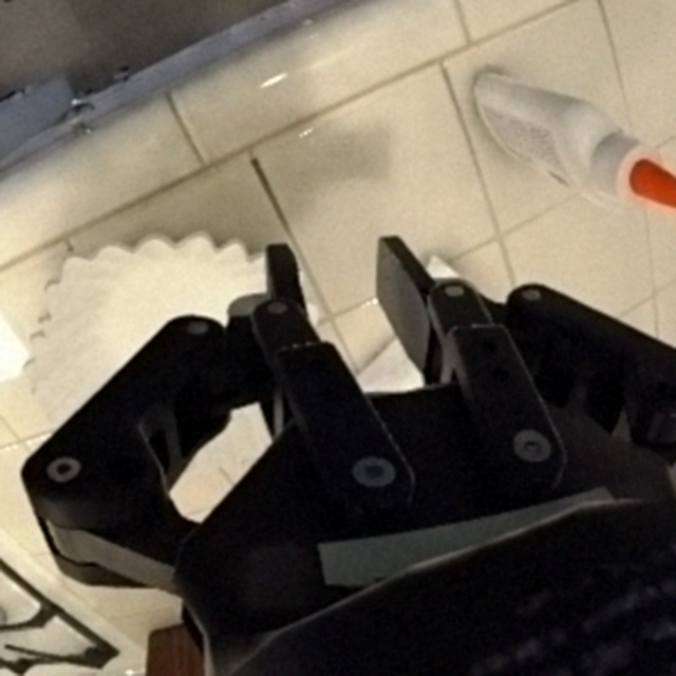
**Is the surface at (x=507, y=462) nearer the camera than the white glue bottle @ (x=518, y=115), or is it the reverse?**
the surface at (x=507, y=462)

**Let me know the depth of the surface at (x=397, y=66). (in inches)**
10.6 inches

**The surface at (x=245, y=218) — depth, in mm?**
295 millimetres

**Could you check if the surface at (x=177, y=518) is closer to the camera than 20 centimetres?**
yes

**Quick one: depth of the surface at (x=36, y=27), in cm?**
92.0 centimetres

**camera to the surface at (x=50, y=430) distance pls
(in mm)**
346 millimetres

